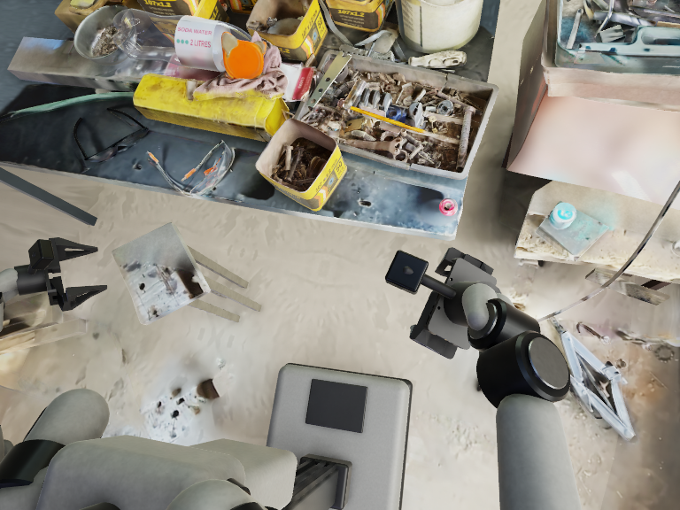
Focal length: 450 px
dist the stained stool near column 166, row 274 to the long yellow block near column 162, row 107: 0.55 m
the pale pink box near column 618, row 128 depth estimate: 0.87 m
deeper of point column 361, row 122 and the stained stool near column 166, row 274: The stained stool near column 166, row 274
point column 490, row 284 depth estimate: 0.53 m
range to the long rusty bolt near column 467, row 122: 0.91 m
